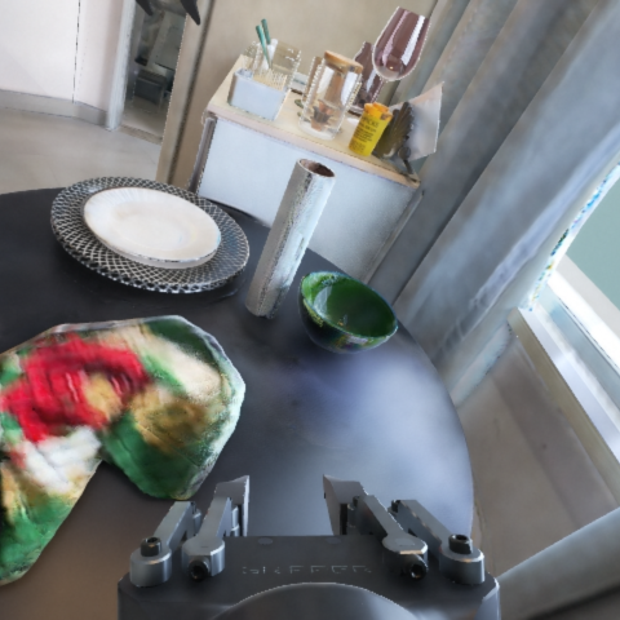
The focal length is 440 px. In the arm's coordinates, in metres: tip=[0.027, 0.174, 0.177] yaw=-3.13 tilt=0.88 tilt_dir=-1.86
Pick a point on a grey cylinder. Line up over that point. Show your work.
Grey cylinder: pixel (305, 217)
Spot straight below the gripper: (206, 594)
Gap right in the image: about 0.044 m
Gap up in the image: about 0.334 m
Image right, in the arm's axes = (cos(yaw), sin(yaw)) = (cos(-3.13), sin(-3.13)) = (-1.000, -0.012)
Image up, in the arm's axes = (-sin(yaw), cos(yaw)) = (0.012, -1.000)
Move = gap right * image right + gap up * image up = 0.044 * (-1.000, -0.012) + 0.334 * (0.012, -1.000) = (-0.040, -0.335) m
New position = tip + move = (0.027, 0.174) + (-0.040, -0.335) = (-0.013, -0.161) m
Length of the move = sqrt((-0.040)^2 + (-0.335)^2) = 0.337 m
Lined up before the move (within 0.02 m)? 0.337 >= 0.02, so no
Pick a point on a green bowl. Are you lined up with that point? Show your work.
Green bowl: pixel (353, 304)
Spot straight below the gripper: (206, 594)
Gap right in the image: about 0.169 m
Gap up in the image: about 0.370 m
Image right, in the arm's axes = (cos(yaw), sin(yaw)) = (cos(-3.13), sin(-3.13)) = (-1.000, -0.012)
Image up, in the arm's axes = (-sin(yaw), cos(yaw)) = (0.012, -1.000)
Move = gap right * image right + gap up * image up = 0.169 * (-1.000, -0.012) + 0.370 * (0.012, -1.000) = (-0.165, -0.372) m
New position = tip + move = (0.027, 0.174) + (-0.165, -0.372) = (-0.138, -0.198) m
Length of the move = sqrt((-0.165)^2 + (-0.372)^2) = 0.407 m
Lined up (within 0.02 m)? 0.407 >= 0.02, so no
